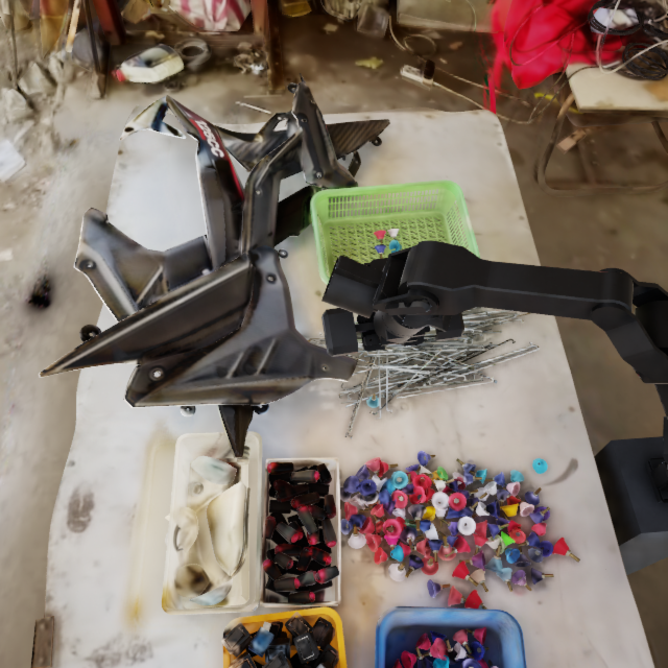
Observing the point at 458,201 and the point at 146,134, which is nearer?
the point at 458,201

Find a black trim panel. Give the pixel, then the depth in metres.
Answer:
(179, 313), 0.885 metres

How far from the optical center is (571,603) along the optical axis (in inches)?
32.88

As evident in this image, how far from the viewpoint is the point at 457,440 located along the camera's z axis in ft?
3.126

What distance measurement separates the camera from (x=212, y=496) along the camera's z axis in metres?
0.881

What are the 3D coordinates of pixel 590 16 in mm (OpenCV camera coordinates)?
(631, -782, 1538)

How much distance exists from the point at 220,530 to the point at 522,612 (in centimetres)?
41.3

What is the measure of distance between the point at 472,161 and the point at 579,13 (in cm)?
64.3

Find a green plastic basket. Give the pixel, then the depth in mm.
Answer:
[316,205], 1085 mm

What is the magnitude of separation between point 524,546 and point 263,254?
1.931ft

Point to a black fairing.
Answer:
(246,147)

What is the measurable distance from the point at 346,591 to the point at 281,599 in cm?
8.7

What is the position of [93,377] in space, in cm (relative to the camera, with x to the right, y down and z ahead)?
(-38.6, 6.9, 100.2)

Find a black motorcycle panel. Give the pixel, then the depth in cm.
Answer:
(257,352), 89.7 cm

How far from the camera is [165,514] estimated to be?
2.933 ft

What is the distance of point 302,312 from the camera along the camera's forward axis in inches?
41.91

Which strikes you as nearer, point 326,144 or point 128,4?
point 326,144

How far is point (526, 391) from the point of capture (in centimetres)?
99.6

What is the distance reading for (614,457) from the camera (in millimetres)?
951

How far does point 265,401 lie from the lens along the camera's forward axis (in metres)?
0.885

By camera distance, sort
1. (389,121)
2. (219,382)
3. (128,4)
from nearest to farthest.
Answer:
(219,382), (389,121), (128,4)
